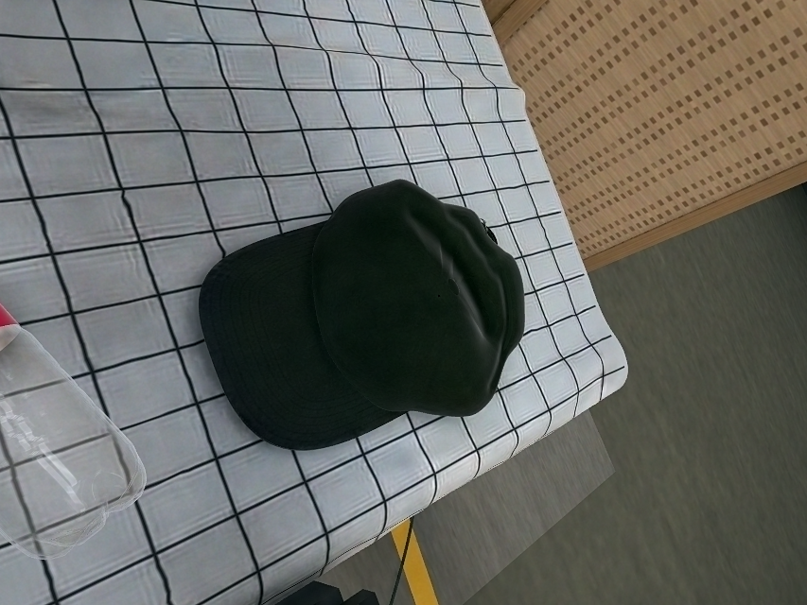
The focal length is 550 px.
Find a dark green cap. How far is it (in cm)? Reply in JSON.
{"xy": [307, 309], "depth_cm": 39.1}
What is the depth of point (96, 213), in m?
0.357
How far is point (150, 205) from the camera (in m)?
0.378
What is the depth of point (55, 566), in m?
0.300
